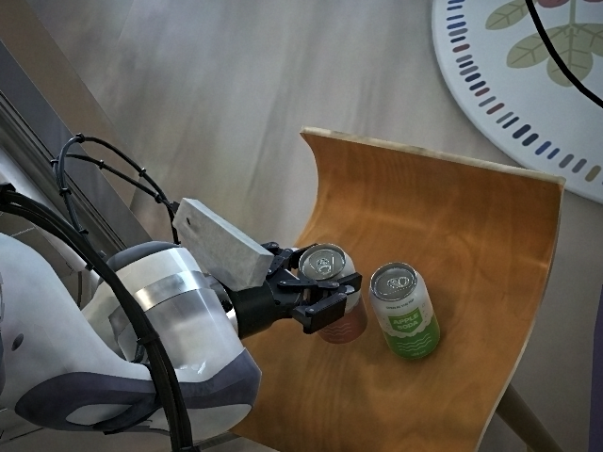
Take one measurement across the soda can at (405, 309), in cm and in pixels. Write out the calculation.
Physical size ~ 6.4 cm
Edges: (377, 319), (430, 301)
Apparent size = sqrt((430 - 377)**2 + (319 - 301)**2) = 56 px
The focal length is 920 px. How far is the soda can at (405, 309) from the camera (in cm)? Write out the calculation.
Depth = focal length * physical size / apparent size = 920 * 6.4 / 56 = 105.1 cm
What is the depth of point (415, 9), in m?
2.352
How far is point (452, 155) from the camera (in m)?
1.118
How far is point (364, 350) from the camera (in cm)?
114.3
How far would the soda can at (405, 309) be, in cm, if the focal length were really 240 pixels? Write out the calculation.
Depth = focal length * physical size / apparent size = 240 * 6.4 / 56 = 27.4 cm
